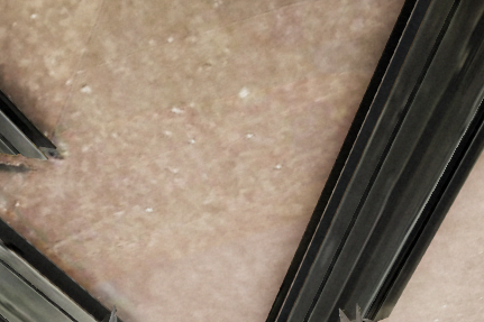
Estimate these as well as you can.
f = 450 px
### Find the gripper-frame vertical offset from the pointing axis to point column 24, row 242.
Down 1.8 cm.

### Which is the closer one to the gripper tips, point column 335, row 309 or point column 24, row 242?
Point column 335, row 309.

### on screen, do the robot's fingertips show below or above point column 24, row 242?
Below.

